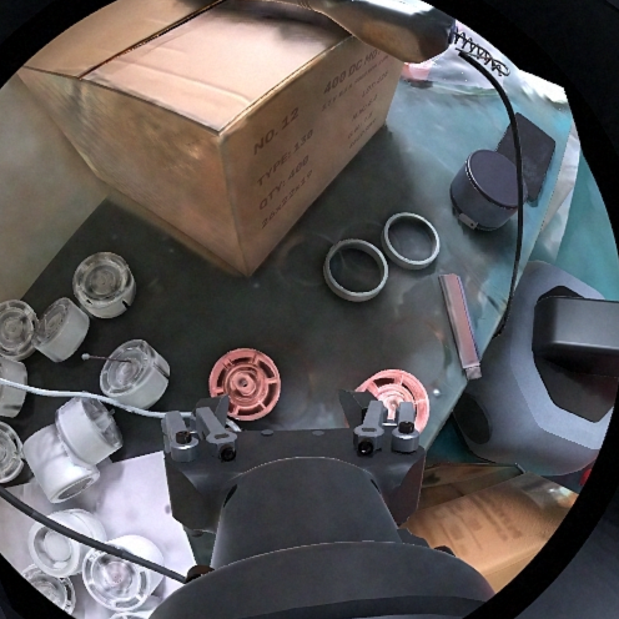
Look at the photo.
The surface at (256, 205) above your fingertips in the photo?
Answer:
Yes.
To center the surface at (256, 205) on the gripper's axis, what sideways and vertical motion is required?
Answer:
Left: 0.018 m and up: 0.124 m.
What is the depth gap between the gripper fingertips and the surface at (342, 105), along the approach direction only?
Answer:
0.025 m.
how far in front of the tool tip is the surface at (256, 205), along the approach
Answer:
0.015 m.
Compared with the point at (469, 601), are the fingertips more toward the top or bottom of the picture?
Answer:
Top.
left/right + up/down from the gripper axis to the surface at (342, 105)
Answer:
Right: 0.045 m and up: 0.209 m.
